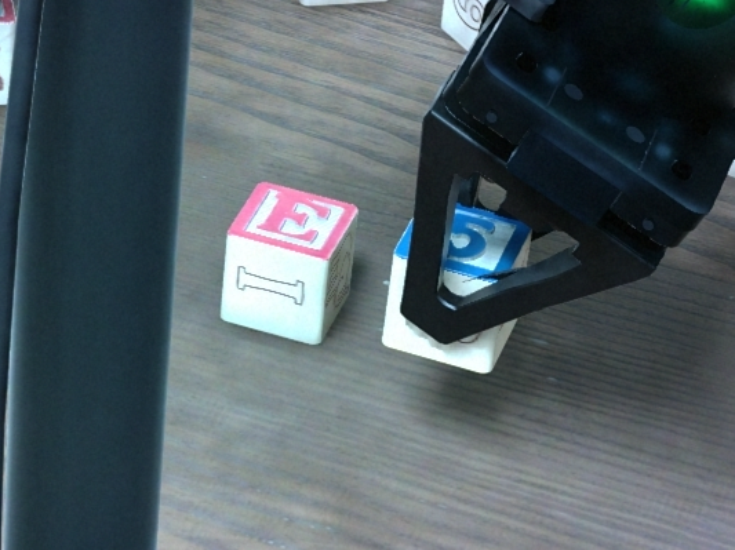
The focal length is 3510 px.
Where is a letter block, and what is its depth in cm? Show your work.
Location: (294, 252)
Edges: (269, 333), (306, 193)
Apparent size = sqrt((306 - 269)**2 + (333 - 193)**2) = 145 px
Physical size ~ 4.1 cm
Distance from the camera = focal length * physical size / apparent size = 3510 * 4.1 / 145 = 99.2 cm
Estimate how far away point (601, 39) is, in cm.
83.3
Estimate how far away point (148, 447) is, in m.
0.549
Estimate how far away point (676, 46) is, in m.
0.826
